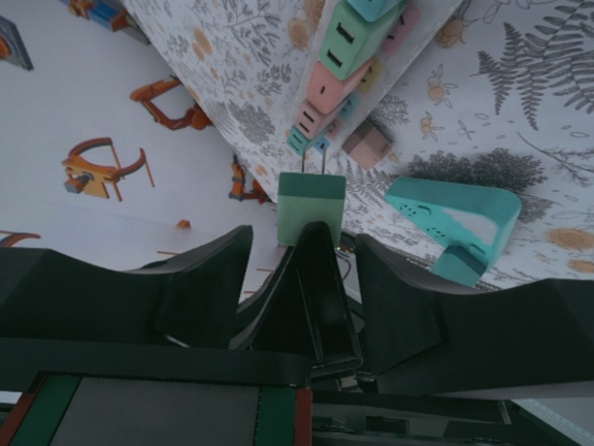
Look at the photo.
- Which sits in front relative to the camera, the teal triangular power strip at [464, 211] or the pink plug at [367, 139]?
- the teal triangular power strip
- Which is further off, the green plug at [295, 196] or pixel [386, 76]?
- pixel [386, 76]
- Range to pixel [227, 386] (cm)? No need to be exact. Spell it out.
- three centimetres
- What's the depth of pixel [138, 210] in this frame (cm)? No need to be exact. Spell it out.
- sixty-seven centimetres
